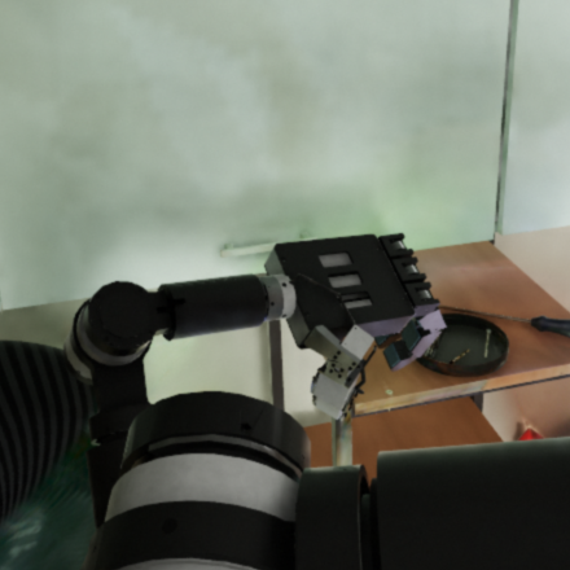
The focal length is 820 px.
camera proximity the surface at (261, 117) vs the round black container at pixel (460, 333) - The surface at (261, 117)
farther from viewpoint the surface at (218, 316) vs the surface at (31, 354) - The surface at (31, 354)
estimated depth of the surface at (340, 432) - 96.2 cm
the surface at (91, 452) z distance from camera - 68.8 cm
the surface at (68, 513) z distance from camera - 101.5 cm
